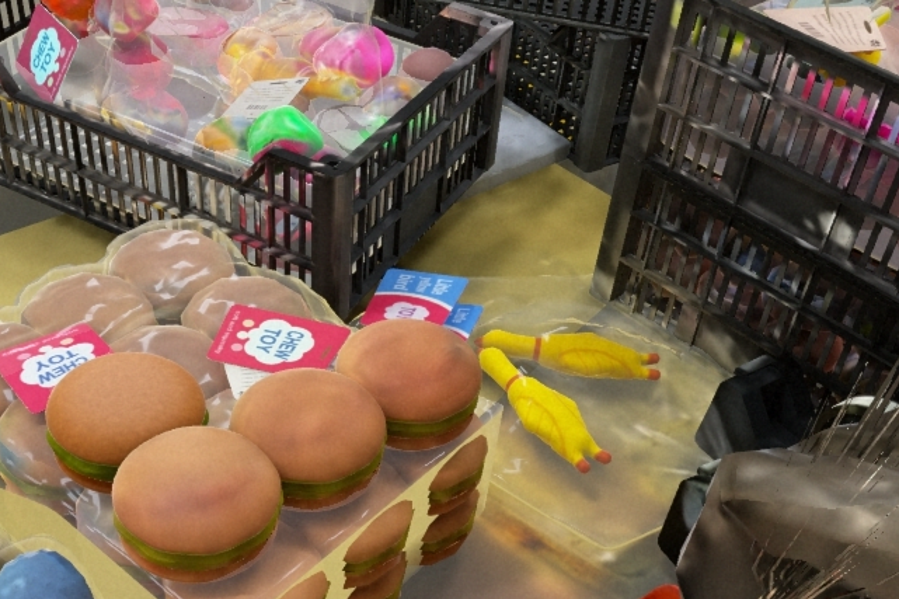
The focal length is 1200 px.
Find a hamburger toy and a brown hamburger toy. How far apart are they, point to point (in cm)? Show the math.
Hamburger toy: pixel (309, 442), depth ~ 64.5 cm
Brown hamburger toy: pixel (105, 414), depth ~ 64.7 cm
Gap across the image ~ 11.1 cm
Depth gap = 64.7 - 64.5 = 0.2 cm
Straight-line distance = sqrt(gap across the image**2 + depth gap**2) = sqrt(11.1**2 + 0.2**2) = 11.1 cm
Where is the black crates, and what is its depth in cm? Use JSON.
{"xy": [629, 198], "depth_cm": 92.6}
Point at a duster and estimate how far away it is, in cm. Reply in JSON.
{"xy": [769, 530], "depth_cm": 36.5}
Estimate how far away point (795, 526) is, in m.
0.358
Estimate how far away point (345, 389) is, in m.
0.677
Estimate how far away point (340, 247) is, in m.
0.858
